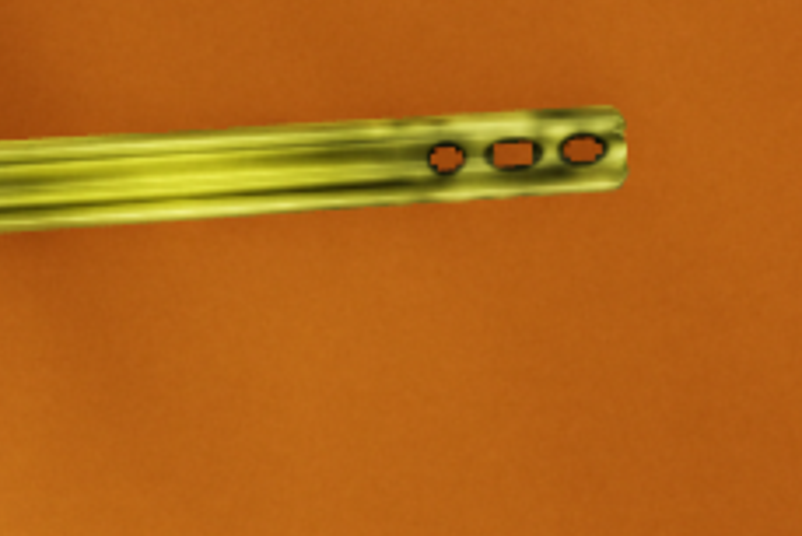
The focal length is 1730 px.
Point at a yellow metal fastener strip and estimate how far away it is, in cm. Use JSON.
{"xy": [208, 176], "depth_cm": 26.0}
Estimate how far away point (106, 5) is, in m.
0.259
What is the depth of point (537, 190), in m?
0.269
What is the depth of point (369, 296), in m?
0.267
